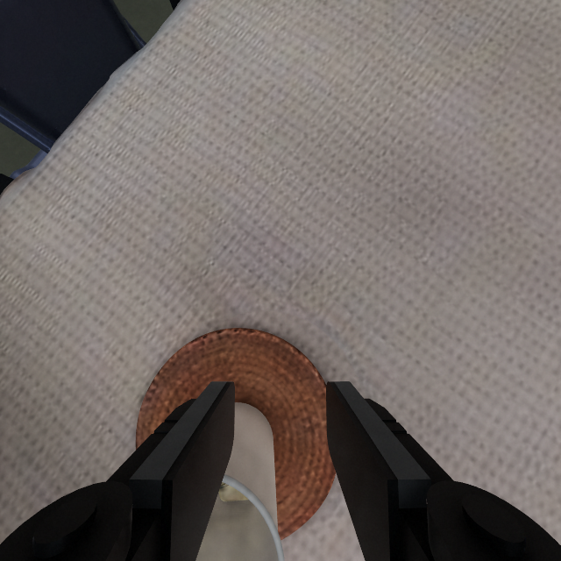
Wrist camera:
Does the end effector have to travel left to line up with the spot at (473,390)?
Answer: no
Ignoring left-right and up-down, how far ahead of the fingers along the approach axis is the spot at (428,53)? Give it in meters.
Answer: 0.113 meters
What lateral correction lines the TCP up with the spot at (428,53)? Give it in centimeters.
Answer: right: 14.0 centimeters
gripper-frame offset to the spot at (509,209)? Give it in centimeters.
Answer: right: 19.8 centimeters / up: 11.1 centimeters / forward: 10.6 centimeters
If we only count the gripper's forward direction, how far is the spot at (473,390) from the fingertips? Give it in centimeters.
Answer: 10.1 centimeters
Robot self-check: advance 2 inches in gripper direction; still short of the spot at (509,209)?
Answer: yes
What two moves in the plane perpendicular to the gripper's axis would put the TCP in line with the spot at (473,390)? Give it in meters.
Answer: right: 0.153 meters / down: 0.038 meters
